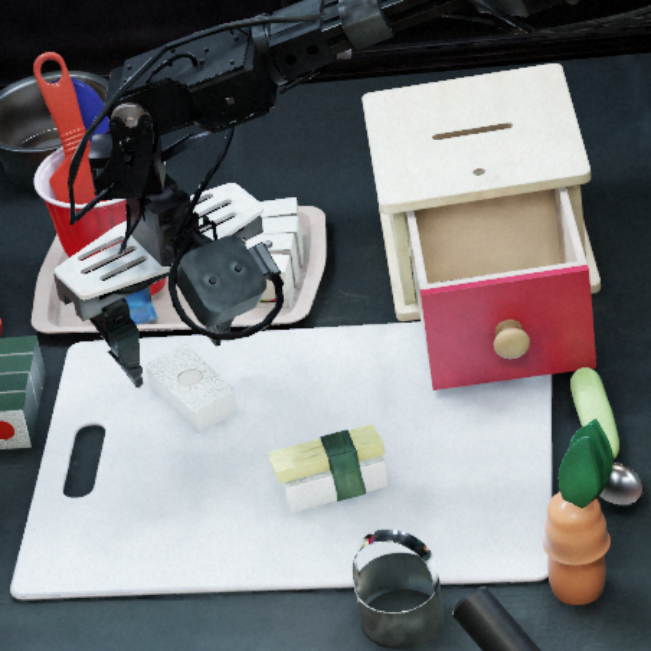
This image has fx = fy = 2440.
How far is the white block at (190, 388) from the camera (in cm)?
175.5
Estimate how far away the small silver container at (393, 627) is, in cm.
164.0
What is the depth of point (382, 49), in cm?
207.0
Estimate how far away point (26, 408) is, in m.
1.780
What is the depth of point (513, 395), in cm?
171.6
